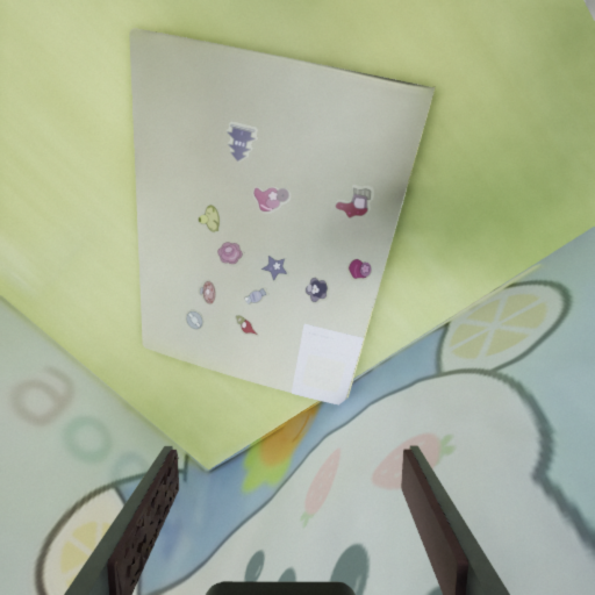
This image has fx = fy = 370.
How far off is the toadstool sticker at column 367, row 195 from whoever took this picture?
12.5 in.
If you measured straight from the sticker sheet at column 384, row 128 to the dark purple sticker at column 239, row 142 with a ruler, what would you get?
4.8 in.
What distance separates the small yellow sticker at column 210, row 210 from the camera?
13.8 in.
